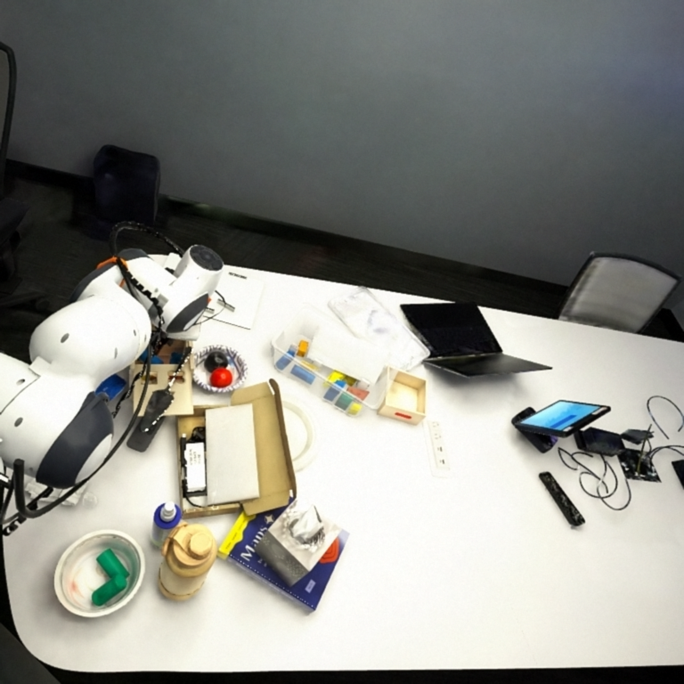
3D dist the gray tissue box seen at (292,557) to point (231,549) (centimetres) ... 16
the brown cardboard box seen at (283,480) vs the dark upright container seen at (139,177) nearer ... brown cardboard box
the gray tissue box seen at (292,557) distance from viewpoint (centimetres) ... 98
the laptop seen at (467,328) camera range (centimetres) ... 180
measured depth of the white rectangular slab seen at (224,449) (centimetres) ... 118
